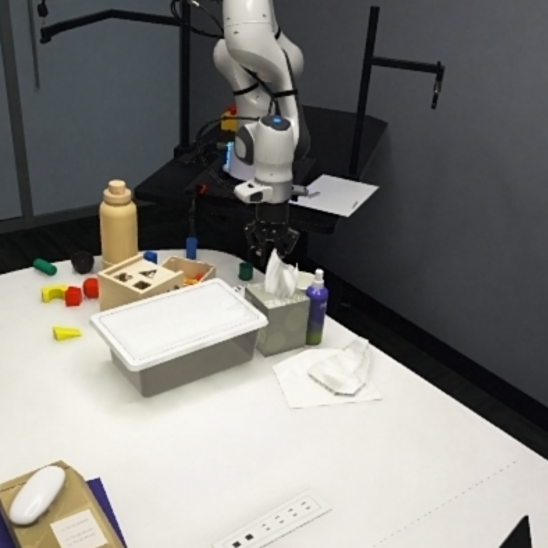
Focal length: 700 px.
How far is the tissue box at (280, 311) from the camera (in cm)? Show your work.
True size ≈ 22.2 cm
Endpoints: (268, 258), (289, 351)
Size in pixels = √((289 - 268)² + (351 - 258)²) = 95 px
Distance from the camera = focal length × true size / size in pixels = 700 × 22.2 / 95 = 163.6 cm
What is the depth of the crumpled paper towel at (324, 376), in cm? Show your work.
True size ≈ 20.7 cm
Endpoints: (280, 386), (368, 368)
Size in pixels = √((368 - 280)² + (386 - 368)²) = 90 px
Distance from the camera = focal length × true size / size in pixels = 700 × 20.7 / 90 = 161.0 cm
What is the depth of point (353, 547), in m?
1.153
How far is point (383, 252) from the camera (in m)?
3.093
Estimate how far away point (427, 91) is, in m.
2.665
